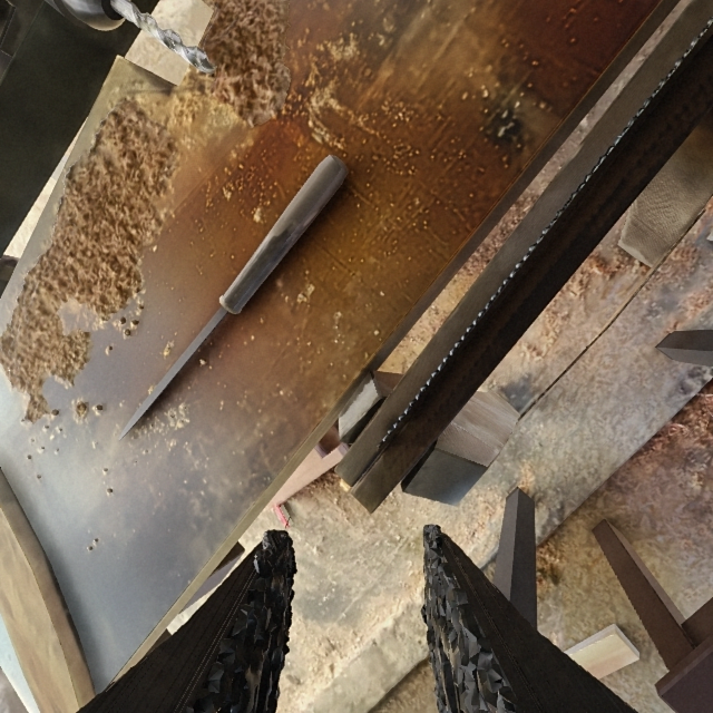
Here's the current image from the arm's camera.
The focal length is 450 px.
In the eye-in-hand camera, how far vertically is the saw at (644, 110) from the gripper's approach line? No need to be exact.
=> Up: 10 cm
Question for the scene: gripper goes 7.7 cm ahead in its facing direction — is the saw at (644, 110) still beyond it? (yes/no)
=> Yes
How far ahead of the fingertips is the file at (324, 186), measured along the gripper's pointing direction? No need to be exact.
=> ~21 cm
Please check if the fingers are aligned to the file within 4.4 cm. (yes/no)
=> No
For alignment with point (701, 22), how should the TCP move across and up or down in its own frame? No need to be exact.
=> Right: 16 cm; up: 14 cm
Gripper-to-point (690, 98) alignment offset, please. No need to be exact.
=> Right: 15 cm; up: 11 cm
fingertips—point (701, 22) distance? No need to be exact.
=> ~27 cm
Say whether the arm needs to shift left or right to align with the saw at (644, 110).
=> Right
